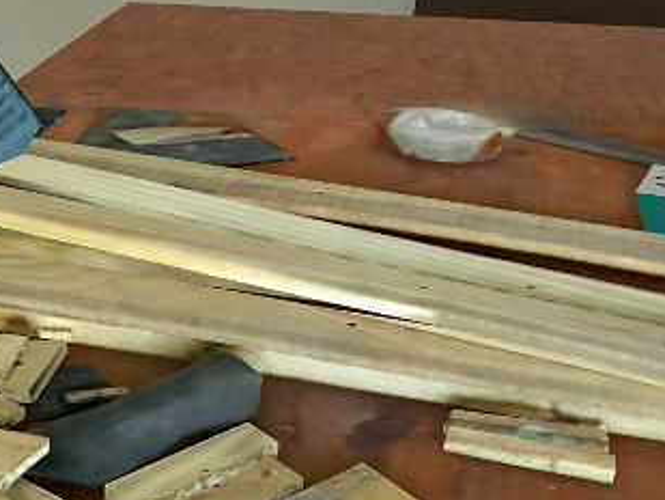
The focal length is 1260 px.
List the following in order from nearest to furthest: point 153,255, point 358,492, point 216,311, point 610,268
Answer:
1. point 358,492
2. point 216,311
3. point 153,255
4. point 610,268

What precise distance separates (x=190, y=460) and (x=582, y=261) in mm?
354

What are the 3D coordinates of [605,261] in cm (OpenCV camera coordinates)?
(17.2, 0.8, 80.1)

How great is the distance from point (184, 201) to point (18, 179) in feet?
0.342

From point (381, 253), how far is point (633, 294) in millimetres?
144

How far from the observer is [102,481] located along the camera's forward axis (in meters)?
0.522

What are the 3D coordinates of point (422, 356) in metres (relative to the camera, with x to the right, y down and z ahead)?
(0.044, 0.052, 0.616)

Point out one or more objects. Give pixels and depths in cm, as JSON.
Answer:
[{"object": "long pine slat", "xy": [558, 380], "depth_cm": 60.8}]

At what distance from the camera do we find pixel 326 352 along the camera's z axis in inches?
24.57

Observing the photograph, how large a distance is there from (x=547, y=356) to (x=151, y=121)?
0.468 meters

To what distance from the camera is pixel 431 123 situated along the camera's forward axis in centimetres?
101.8

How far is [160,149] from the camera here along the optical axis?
3.057ft

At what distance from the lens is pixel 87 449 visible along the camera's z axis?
0.527 m

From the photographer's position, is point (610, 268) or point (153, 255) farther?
point (610, 268)

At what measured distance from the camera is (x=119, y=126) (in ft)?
3.196

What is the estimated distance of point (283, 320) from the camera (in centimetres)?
63.5

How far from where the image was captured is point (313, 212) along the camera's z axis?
823 mm

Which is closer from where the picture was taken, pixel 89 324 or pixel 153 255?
pixel 89 324
